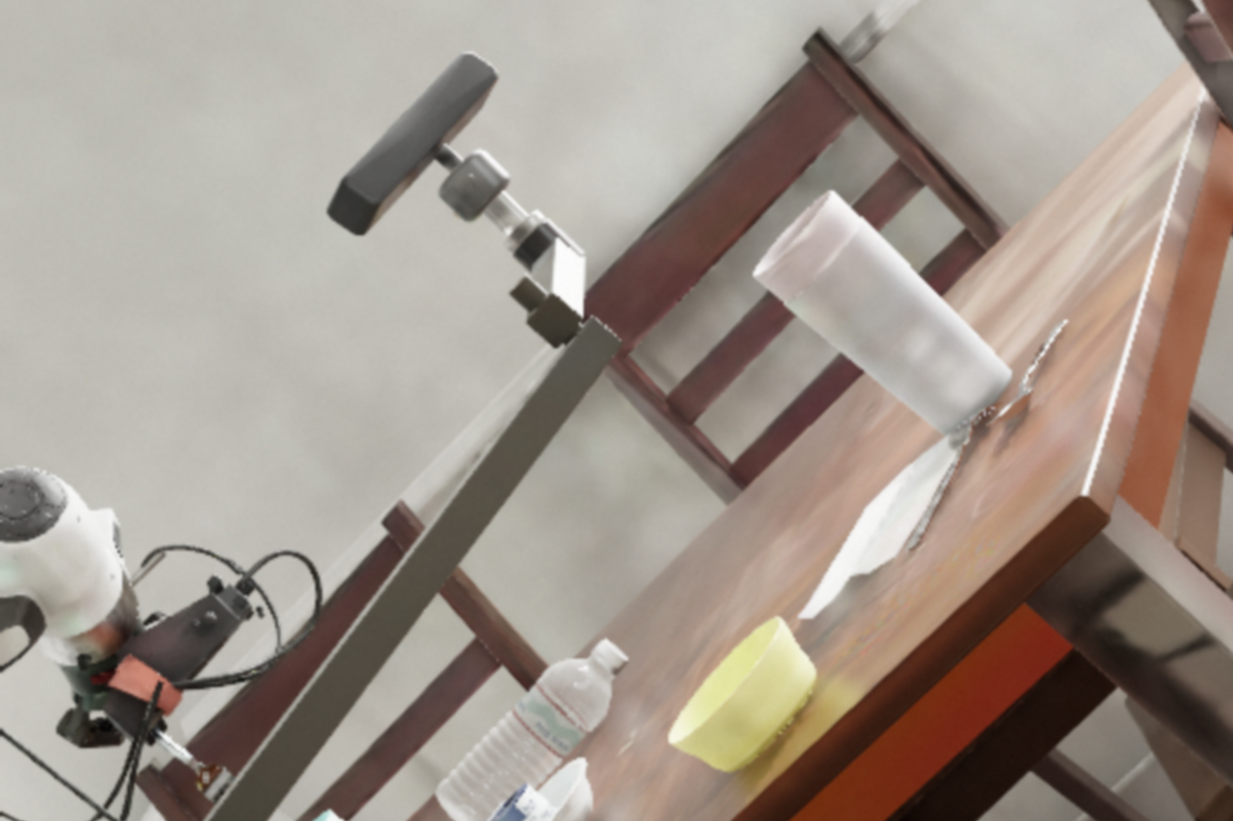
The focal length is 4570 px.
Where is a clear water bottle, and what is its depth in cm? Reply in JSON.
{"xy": [577, 681], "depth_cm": 384.1}
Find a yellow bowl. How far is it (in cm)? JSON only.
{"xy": [782, 669], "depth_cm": 322.1}
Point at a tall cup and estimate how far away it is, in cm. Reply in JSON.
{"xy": [878, 288], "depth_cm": 345.8}
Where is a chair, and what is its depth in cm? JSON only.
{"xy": [347, 801], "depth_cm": 457.8}
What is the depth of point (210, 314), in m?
4.83
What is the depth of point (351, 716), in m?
4.98
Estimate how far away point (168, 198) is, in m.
4.79
